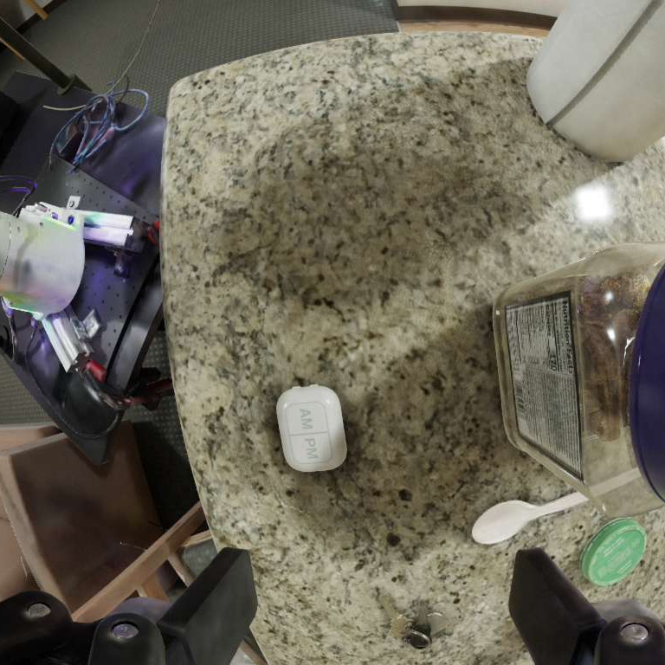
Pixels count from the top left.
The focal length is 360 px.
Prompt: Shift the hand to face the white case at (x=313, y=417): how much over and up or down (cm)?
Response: left 4.5, up 2.4

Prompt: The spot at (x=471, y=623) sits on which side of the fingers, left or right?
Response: right

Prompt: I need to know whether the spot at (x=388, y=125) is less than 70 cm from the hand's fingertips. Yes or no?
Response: Yes

